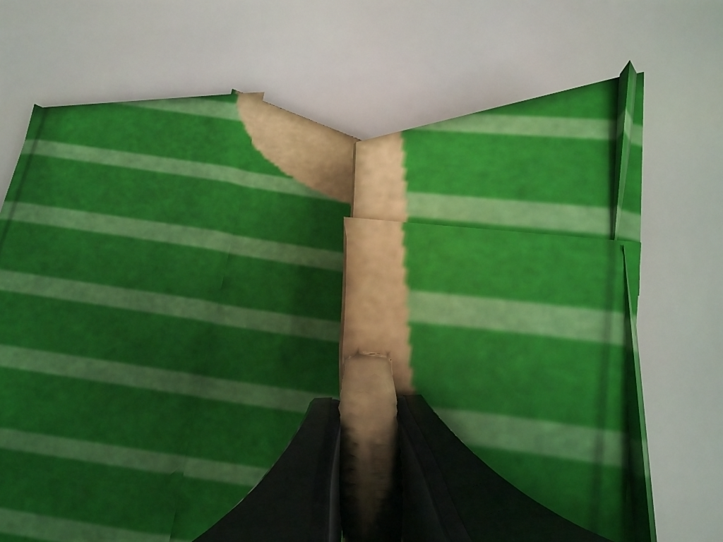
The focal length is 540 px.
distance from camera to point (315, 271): 19.9cm
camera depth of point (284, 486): 8.3cm
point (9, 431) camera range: 18.1cm
